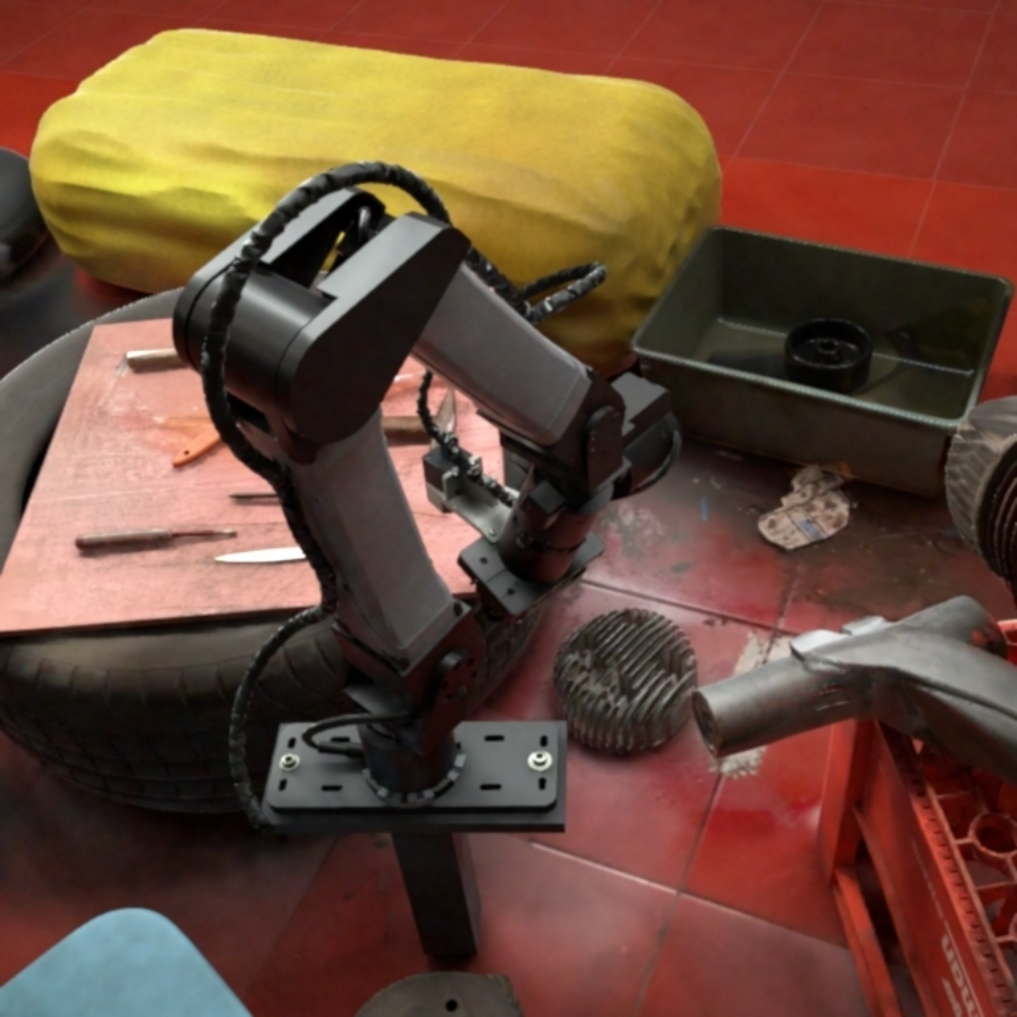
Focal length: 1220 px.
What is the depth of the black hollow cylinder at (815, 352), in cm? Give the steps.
Physical span ~ 10.2 cm
Endpoints: (784, 347), (871, 362)
Apparent span = sqrt((871 - 784)**2 + (362 - 347)**2) = 88 px
Distance from the camera = focal length * physical span / apparent span = 1220 * 10.2 / 88 = 141.4 cm
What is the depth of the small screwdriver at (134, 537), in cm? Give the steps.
Physical span ~ 12.7 cm
Endpoints: (74, 543), (222, 529)
Apparent span = sqrt((222 - 74)**2 + (543 - 529)**2) = 149 px
Distance from the camera = focal length * physical span / apparent span = 1220 * 12.7 / 149 = 104.0 cm
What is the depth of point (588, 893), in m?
1.03
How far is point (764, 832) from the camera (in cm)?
105.4
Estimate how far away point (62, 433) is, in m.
1.19
